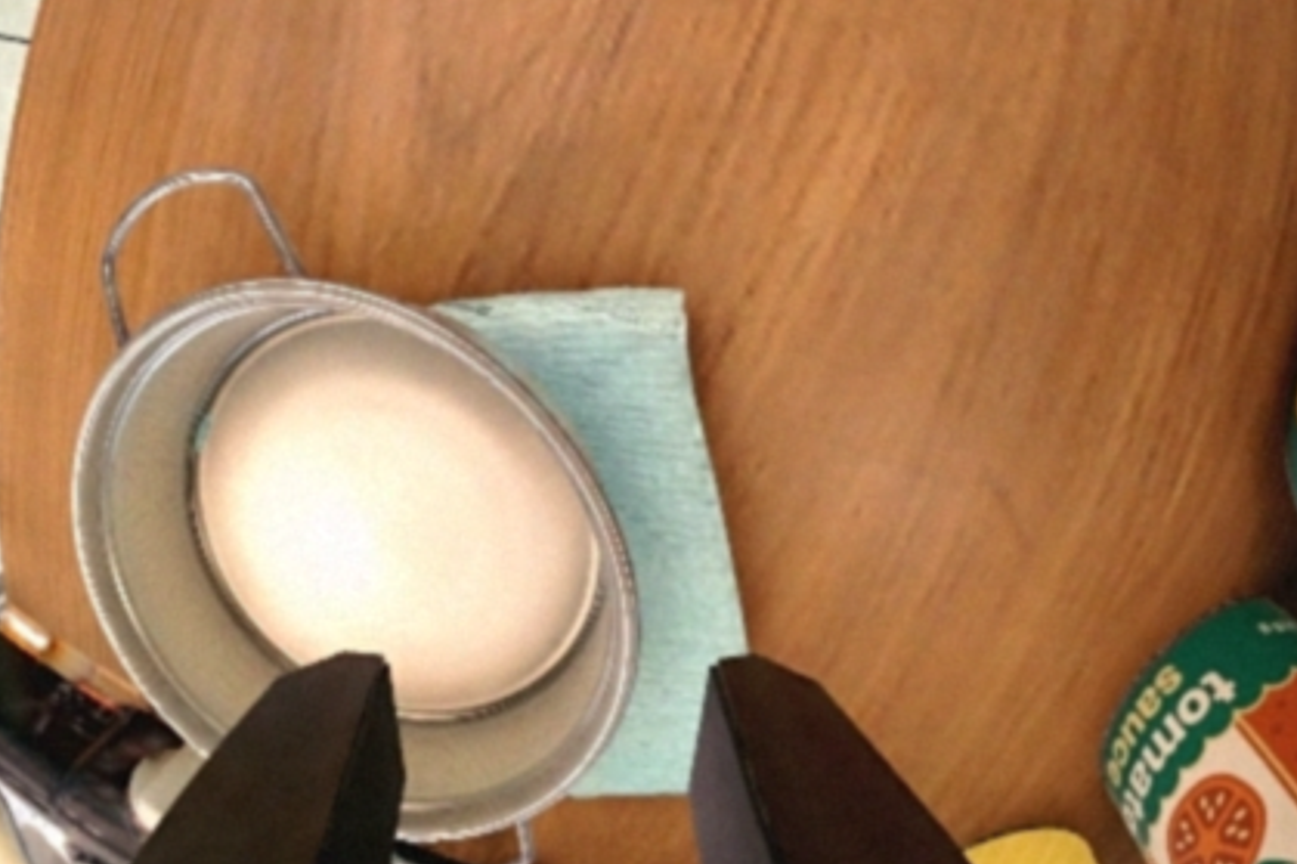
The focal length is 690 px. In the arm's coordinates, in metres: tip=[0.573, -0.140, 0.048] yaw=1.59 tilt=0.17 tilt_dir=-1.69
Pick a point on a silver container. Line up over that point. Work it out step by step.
Silver container: pixel (382, 506)
Going straight down, the gripper lands at: (595, 561)
Gap right in the picture ~ -0.040 m
Gap up in the picture ~ 0.008 m
Picture right, in the arm's axes = (cos(yaw), sin(yaw)) = (cos(1.59), sin(1.59)) = (-0.019, 1.000)
Picture up, in the arm's axes = (-sin(yaw), cos(yaw)) = (-1.000, -0.019)
Move = gap right * picture right + gap up * picture up = -0.040 * (-0.019, 1.000) + 0.008 * (-1.000, -0.019) = (-0.007, -0.040) m
New position = tip + move = (0.573, -0.140) + (-0.007, -0.040) = (0.566, -0.180) m
Length of the move = sqrt((-0.007)**2 + (-0.040)**2) = 0.041 m
Lined up already (within 0.02 m)? 0.041 >= 0.02, so no
